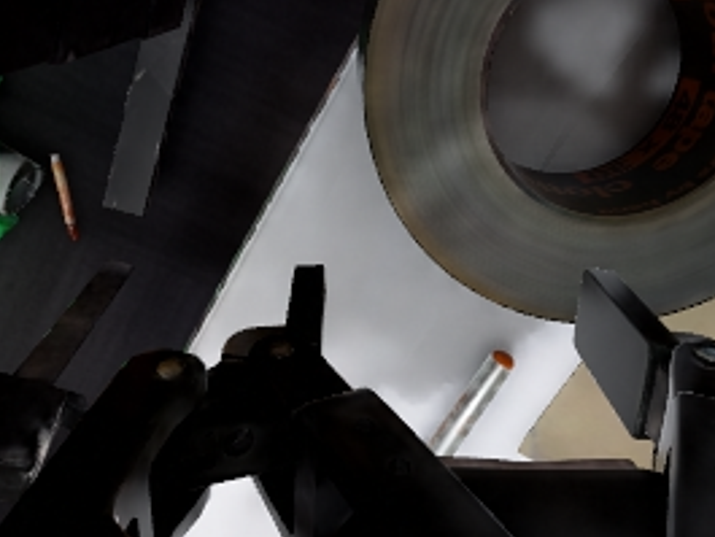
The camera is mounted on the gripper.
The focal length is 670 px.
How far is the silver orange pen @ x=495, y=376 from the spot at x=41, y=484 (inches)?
7.8 inches
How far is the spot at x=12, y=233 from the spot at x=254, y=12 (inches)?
19.4 inches
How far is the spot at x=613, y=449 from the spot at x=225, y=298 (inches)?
6.7 inches
